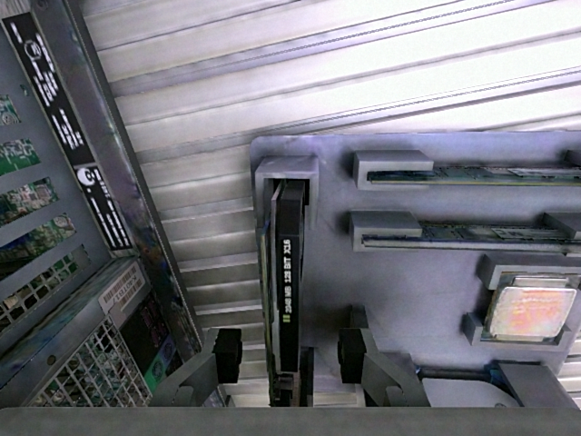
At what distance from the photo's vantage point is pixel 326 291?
213mm

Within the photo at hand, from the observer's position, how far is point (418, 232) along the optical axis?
162mm

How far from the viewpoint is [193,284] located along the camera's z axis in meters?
0.228

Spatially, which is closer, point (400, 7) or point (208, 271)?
point (400, 7)

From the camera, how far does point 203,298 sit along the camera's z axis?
0.762 feet

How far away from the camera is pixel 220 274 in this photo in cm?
22.2

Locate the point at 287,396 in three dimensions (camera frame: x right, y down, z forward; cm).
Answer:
(-0.2, 9.7, 16.8)

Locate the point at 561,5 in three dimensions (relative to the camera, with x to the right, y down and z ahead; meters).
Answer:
(0.125, -0.098, 0.142)

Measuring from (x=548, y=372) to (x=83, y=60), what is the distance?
341 mm

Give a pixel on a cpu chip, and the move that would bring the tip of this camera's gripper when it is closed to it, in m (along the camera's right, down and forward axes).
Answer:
(526,310), offset (0.145, -0.001, 0.039)

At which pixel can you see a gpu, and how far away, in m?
[280,226], 0.121 m

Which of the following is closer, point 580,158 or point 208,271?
point 580,158

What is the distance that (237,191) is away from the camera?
19.4 cm

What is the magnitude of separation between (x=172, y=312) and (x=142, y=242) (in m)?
0.056

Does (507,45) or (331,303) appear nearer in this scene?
(507,45)

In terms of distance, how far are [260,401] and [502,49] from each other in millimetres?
307

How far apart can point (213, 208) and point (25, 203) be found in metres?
0.108

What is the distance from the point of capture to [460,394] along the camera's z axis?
21.3 centimetres

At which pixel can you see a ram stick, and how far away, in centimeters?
(450,232), 17.0 centimeters

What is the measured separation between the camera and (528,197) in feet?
0.572
